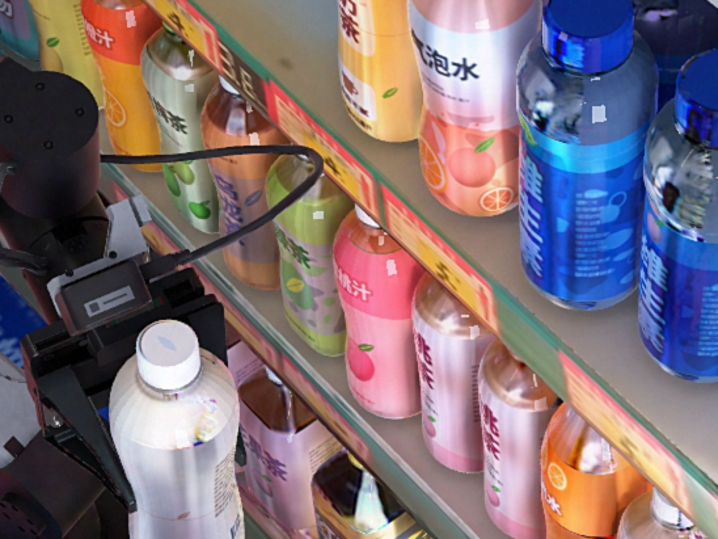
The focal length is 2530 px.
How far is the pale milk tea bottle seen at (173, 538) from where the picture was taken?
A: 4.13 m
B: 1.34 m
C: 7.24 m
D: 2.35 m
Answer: B
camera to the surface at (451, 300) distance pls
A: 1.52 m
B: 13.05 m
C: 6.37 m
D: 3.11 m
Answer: A
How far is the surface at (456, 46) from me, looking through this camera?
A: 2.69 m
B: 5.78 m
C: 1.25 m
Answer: C
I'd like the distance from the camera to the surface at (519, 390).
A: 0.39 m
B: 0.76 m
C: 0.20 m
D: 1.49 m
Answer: D
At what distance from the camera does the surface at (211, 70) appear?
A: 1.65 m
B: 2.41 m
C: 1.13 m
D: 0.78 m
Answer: A
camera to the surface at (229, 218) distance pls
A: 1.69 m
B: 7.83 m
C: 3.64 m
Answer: A
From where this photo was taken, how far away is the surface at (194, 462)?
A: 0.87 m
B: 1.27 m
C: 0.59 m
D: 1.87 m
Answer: B
